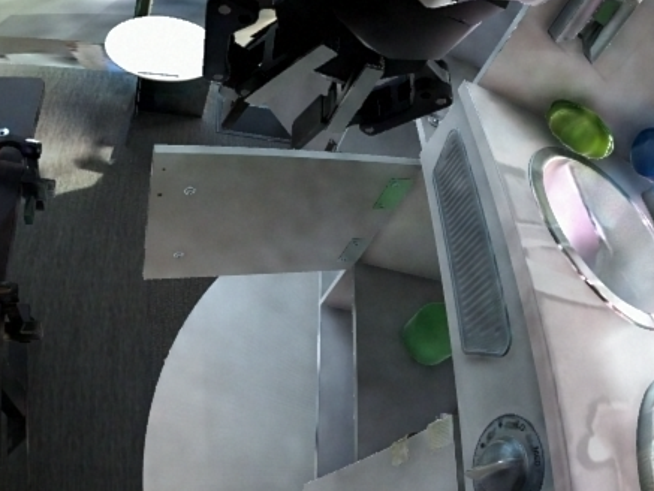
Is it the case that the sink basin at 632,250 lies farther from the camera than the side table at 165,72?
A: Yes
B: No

B

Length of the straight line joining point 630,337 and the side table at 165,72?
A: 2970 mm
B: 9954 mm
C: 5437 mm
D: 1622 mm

D

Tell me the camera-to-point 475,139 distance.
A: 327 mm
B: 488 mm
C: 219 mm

A

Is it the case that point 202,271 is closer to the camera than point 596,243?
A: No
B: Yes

A

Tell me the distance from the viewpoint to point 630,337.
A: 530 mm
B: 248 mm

B

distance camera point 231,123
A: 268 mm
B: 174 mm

A

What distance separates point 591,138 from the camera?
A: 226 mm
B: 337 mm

B

